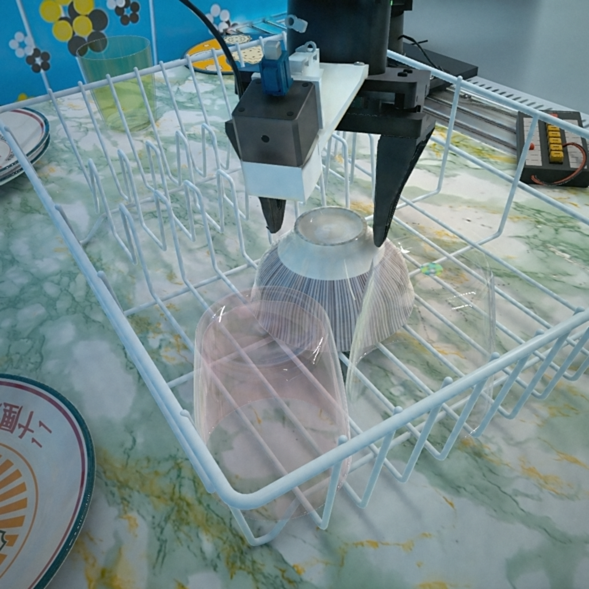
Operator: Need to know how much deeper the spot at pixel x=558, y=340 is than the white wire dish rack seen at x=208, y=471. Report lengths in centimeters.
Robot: 7.1 cm
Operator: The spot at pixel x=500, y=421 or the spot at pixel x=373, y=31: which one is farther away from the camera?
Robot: The spot at pixel x=500, y=421
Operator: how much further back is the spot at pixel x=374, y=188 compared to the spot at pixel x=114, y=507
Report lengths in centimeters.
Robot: 17.1 cm
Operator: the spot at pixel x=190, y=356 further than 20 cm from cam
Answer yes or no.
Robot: Yes
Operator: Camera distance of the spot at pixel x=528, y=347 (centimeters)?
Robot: 26.2 cm
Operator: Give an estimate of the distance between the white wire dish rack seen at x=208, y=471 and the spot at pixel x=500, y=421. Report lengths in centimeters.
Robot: 22.2 cm
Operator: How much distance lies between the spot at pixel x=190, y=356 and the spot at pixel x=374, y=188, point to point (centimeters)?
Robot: 20.8 cm
